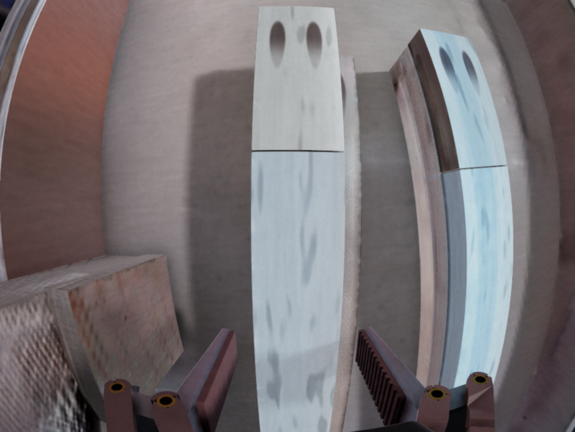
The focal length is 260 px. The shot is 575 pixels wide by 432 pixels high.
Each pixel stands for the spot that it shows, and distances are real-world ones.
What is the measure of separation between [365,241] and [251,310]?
9.7 cm

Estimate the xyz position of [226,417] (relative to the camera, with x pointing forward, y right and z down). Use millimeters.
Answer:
(182, -57, 187)

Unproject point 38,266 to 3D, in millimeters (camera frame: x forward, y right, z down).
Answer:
(103, -153, 31)

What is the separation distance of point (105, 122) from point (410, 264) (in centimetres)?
27.8

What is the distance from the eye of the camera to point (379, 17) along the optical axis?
0.17 metres

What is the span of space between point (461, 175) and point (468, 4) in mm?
253

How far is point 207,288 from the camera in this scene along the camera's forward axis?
17.8 centimetres

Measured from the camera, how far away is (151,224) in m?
0.18

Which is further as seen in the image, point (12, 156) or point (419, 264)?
point (419, 264)

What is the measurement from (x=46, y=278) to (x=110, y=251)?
87 millimetres

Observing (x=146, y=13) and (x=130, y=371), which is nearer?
(x=130, y=371)

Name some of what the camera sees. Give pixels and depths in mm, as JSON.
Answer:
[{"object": "wooden offcut", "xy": [410, 68], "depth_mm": 139}, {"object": "pale blue offcut", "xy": [453, 85], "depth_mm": 112}, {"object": "pale blue wooden strip", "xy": [487, 311], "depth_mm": 117}]

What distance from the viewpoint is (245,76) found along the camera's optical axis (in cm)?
17.3

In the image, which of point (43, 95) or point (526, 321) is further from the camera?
point (526, 321)

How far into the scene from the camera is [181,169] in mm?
175

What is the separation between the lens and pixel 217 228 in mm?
176

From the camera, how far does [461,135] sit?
0.372ft

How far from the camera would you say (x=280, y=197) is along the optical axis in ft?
0.38
